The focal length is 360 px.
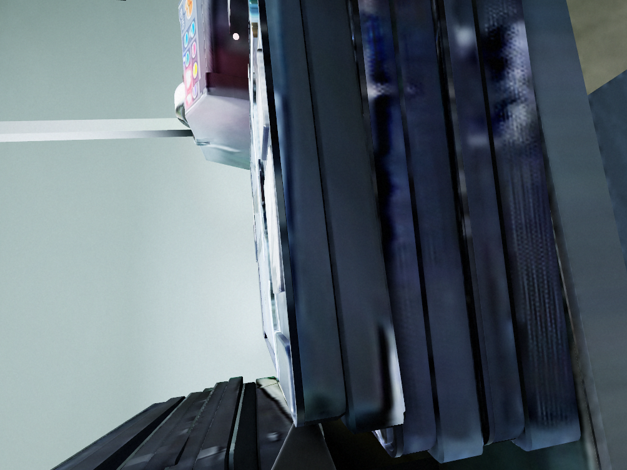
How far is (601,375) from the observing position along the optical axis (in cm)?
10.5

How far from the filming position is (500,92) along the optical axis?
0.366ft

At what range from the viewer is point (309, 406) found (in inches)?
3.26

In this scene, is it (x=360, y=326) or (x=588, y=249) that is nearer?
(x=360, y=326)

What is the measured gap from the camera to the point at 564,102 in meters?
0.117

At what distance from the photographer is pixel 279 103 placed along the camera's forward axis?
9.5cm

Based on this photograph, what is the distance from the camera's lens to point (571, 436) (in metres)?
0.107

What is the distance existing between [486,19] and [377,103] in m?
0.047

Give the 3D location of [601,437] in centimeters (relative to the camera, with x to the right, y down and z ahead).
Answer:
(8.2, 5.8, 10.3)

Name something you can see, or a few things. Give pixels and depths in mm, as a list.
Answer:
- tablet housing (354, 336): 88 mm

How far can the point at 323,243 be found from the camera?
3.56 inches

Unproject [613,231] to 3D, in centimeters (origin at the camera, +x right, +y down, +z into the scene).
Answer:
(9.4, -0.1, 11.3)

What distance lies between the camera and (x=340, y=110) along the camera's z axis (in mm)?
99

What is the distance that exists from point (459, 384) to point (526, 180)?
0.064m

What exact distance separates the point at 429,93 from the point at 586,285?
0.245 ft

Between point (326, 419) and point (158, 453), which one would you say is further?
point (158, 453)

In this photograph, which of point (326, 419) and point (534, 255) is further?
point (534, 255)

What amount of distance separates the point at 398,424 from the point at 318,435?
2.0cm
